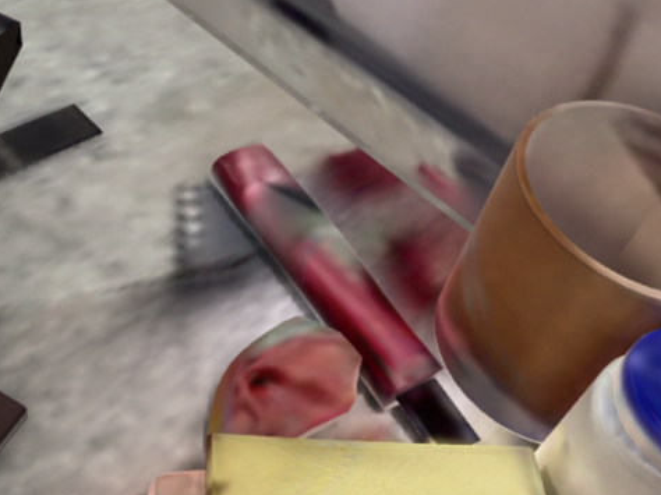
I need to know which is nearer the camera, the surface at (181, 445) or the surface at (126, 250). Answer in a sentence. The surface at (181, 445) sits closer.
What is the depth value of the surface at (453, 0)? Measure in meters. Tell me briefly. 0.326 meters from the camera.
How far back from the lens is the surface at (635, 272)? Measure in meters. Tell me briefly. 0.310 meters, roughly.
Identify the one closer to the camera: the surface at (580, 31) or the surface at (289, 165). Tell me briefly. The surface at (580, 31), it seems.
Guess how far the surface at (370, 494) is from the lens. Measure in meters. Answer in a sentence. The camera is 0.216 meters from the surface at (370, 494).
